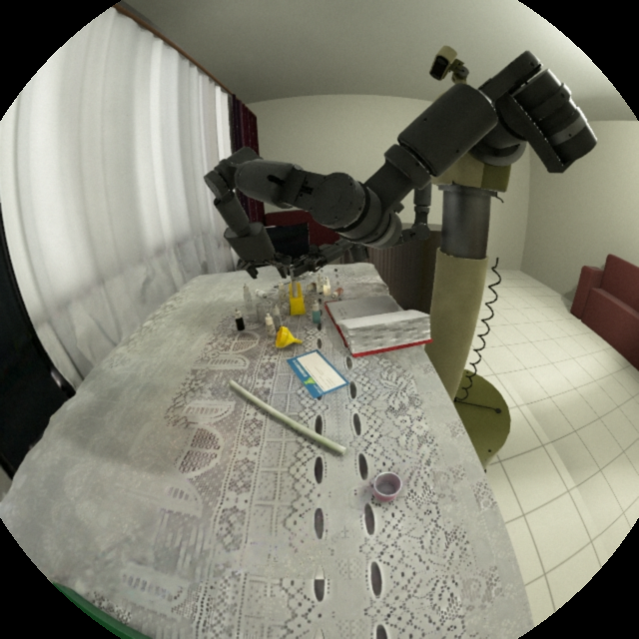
Operator: I want to know how far the small pink cup seen at (x=393, y=484) is from the camera. [centimeters] Answer in a sentence.
Robot: The camera sees the small pink cup seen at (x=393, y=484) at a depth of 29.5 cm.
Operator: I want to know how far the open notebook seen at (x=381, y=318) is from the camera. [centimeters] Answer in a sentence.
Robot: The camera sees the open notebook seen at (x=381, y=318) at a depth of 62.8 cm.
Operator: I want to know how far the pale green straw seen at (x=314, y=434) is from the camera. [centimeters] Answer in a sentence.
Robot: The camera sees the pale green straw seen at (x=314, y=434) at a depth of 38.2 cm.
